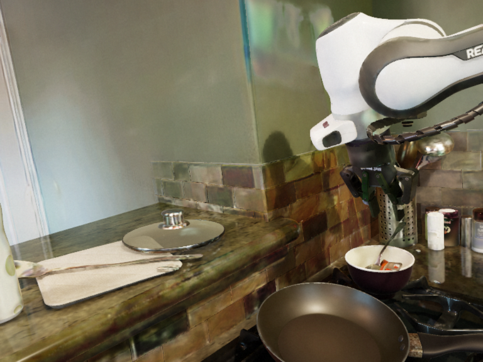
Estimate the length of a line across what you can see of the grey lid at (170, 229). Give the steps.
True size ~ 18.7 cm
Endpoints: (125, 234), (223, 225)
Size in pixels = sqrt((223 - 125)**2 + (234 - 225)**2) = 98 px
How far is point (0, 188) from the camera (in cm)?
182.2
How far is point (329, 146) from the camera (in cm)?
60.6
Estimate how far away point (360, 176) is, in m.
0.68
